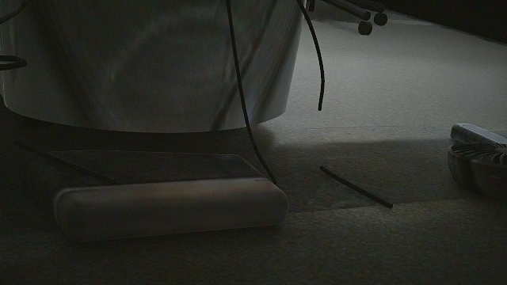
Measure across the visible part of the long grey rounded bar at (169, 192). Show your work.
True span ≈ 33.0 cm
Opposite edges: (35, 197), (278, 188)
Span in the image = √((278 - 35)² + (197 - 188)²) = 243 px
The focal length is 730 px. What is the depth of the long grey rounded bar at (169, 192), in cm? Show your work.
Distance = focal length × true span / span in the image = 730 × 33.0 / 243 = 99.1 cm
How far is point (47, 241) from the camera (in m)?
0.914
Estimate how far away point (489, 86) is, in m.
2.201
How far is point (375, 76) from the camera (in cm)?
215.1
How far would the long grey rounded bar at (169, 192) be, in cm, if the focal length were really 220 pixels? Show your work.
Distance = focal length × true span / span in the image = 220 × 33.0 / 243 = 29.9 cm
